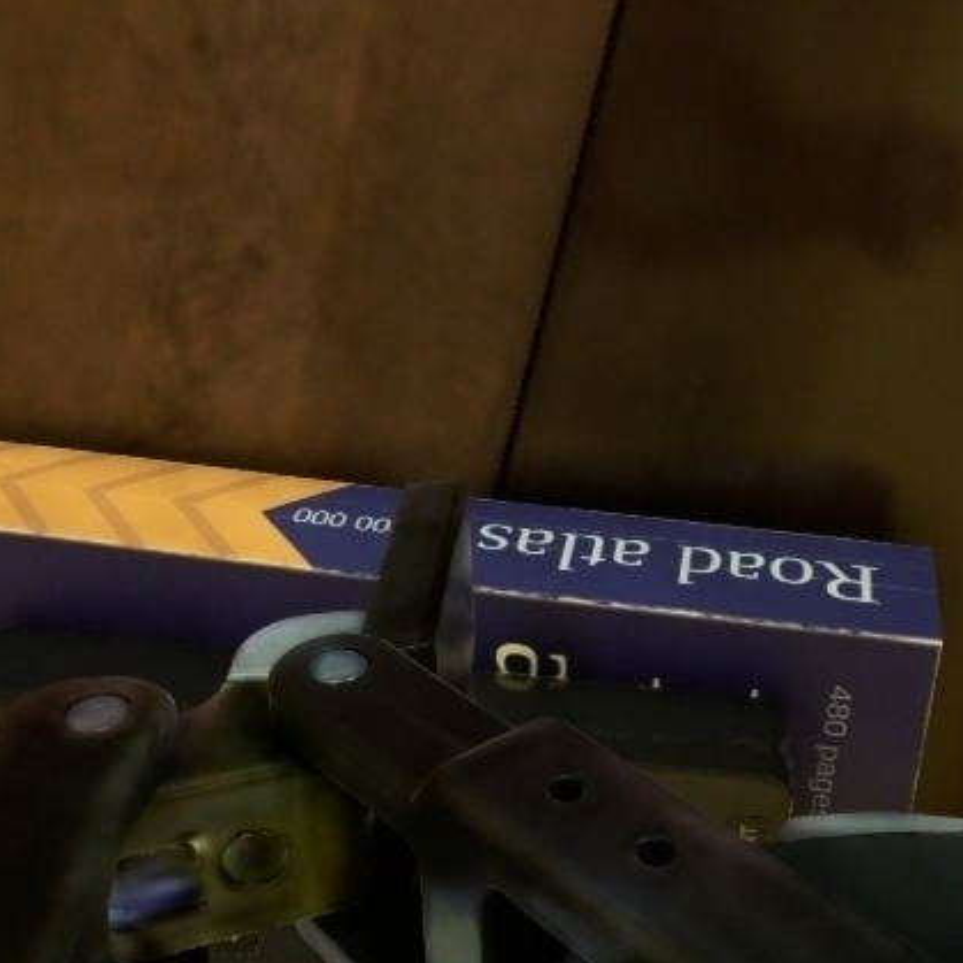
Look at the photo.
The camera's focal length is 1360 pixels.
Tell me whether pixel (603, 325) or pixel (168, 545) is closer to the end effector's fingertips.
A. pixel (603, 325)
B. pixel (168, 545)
A. pixel (603, 325)
